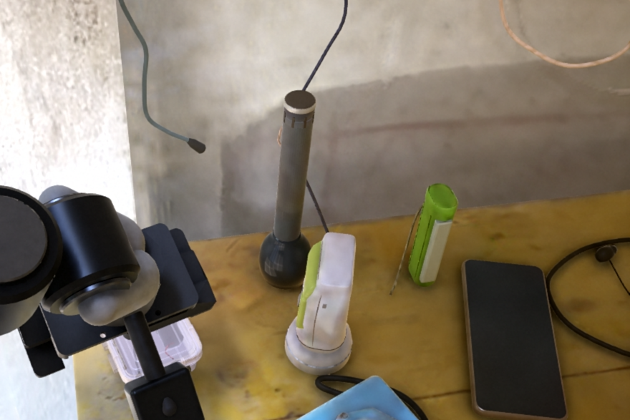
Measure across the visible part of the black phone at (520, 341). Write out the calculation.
Real size ~ 7.9 cm
Opposite edges: (467, 346), (554, 339)
Size in pixels = sqrt((554 - 467)**2 + (346 - 339)**2) = 87 px
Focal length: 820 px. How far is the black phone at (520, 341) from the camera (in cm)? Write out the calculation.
Depth = focal length * real size / size in pixels = 820 * 7.9 / 87 = 74.5 cm
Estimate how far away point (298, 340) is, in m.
0.681
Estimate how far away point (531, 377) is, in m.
0.695
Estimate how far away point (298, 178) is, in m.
0.682
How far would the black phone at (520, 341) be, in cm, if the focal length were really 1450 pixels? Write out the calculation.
Depth = focal length * real size / size in pixels = 1450 * 7.9 / 87 = 131.7 cm
